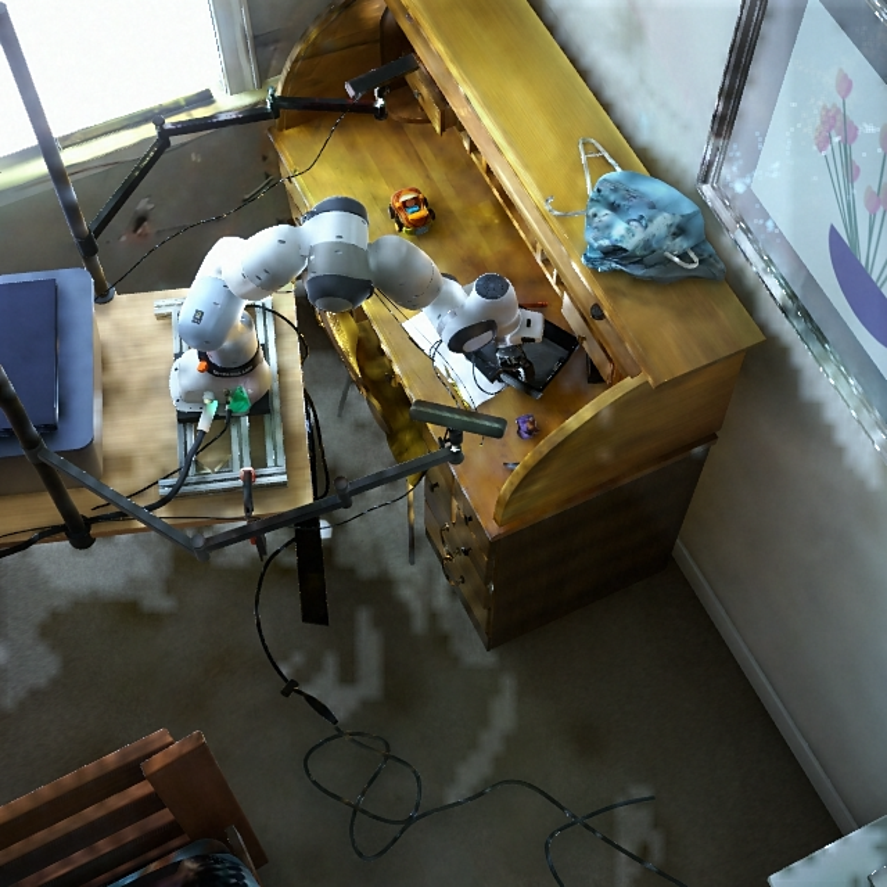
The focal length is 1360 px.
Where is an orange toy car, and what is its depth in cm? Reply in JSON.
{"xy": [413, 201], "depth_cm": 324.4}
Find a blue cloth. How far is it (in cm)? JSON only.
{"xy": [634, 209], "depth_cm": 264.6}
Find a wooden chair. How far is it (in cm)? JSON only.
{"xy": [347, 333], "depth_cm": 343.4}
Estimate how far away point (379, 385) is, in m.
3.38
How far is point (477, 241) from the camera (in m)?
3.25
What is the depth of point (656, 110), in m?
2.77
